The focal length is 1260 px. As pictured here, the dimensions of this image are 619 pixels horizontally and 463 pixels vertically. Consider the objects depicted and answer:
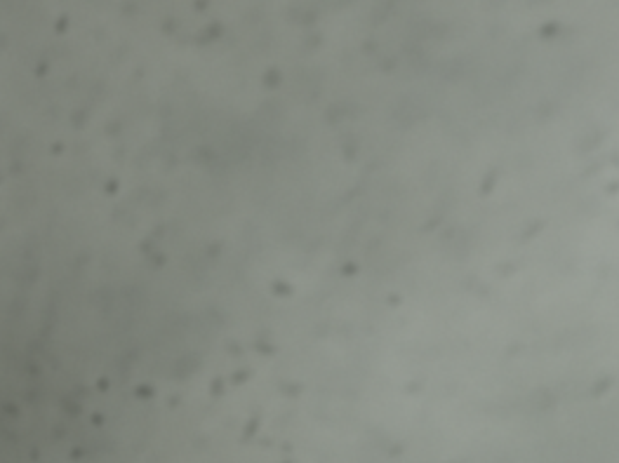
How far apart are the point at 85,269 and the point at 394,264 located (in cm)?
4.3

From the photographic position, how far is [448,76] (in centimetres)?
16.1

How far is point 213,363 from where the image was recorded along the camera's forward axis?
178 millimetres

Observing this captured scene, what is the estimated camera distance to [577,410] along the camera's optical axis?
171mm

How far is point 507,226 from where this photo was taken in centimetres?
16.6

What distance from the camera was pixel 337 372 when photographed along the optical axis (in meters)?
0.17

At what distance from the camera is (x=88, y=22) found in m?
0.17

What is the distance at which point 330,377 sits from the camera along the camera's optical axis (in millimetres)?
176

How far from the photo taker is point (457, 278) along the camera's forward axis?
0.17m

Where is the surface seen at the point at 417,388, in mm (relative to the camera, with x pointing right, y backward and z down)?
(15, -174, 22)

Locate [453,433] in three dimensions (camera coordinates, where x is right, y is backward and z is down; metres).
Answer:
(0.020, -0.175, 0.028)

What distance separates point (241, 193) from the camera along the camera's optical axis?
17.0cm

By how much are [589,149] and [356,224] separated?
3.1cm

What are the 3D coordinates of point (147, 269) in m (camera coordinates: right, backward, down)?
(-0.023, -0.175, 0.005)
